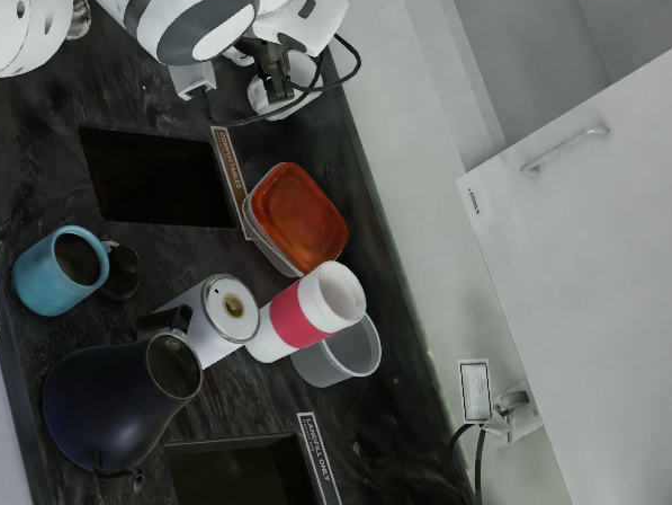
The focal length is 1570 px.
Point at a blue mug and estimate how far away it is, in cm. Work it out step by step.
Location: (57, 288)
Endpoints: (20, 299), (101, 241)
Size in the image = √((101 - 20)² + (299 - 241)²) = 100 px
Physical size ≈ 11.5 cm
Distance = focal length · physical size / size in the image = 1570 · 11.5 / 100 = 180.6 cm
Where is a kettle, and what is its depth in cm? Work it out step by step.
Location: (82, 409)
Endpoints: (75, 463), (167, 310)
Size in the image = √((167 - 75)² + (463 - 310)²) = 179 px
Physical size ≈ 20.4 cm
Distance = focal length · physical size / size in the image = 1570 · 20.4 / 179 = 178.9 cm
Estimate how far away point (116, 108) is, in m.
2.114
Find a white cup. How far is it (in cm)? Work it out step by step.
Location: (325, 313)
Endpoints: (288, 286), (316, 342)
Size in the image = √((316 - 288)² + (342 - 286)²) = 63 px
Physical size ≈ 8.2 cm
Distance = focal length · physical size / size in the image = 1570 · 8.2 / 63 = 204.3 cm
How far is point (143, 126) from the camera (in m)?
2.137
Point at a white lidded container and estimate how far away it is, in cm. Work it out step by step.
Location: (204, 327)
Endpoints: (192, 287), (232, 351)
Size in the image = √((232 - 192)² + (351 - 287)²) = 75 px
Physical size ≈ 9.1 cm
Distance = focal length · physical size / size in the image = 1570 · 9.1 / 75 = 190.5 cm
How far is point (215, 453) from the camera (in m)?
2.421
